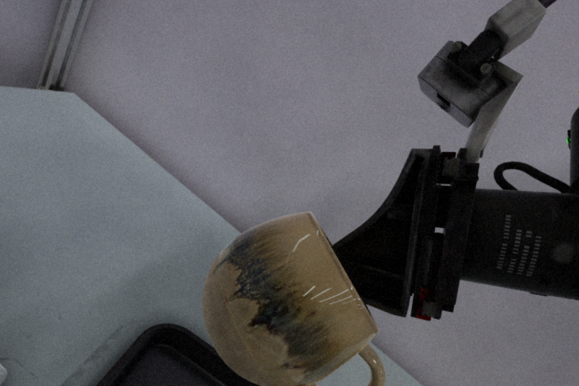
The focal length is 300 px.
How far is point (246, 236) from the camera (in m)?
0.177
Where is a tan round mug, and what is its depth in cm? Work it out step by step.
Pixel: (293, 273)
Endpoints: (227, 366), (356, 292)
Span in pixels = √((356 − 227)² + (366 − 292)²) = 149 px
Physical span ≈ 8.1 cm
Distance from the camera = focal length × physical span ÷ span in pixels = 300 × 8.1 ÷ 149 = 16.3 cm
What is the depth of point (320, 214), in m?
0.560
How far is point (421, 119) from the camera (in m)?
0.467
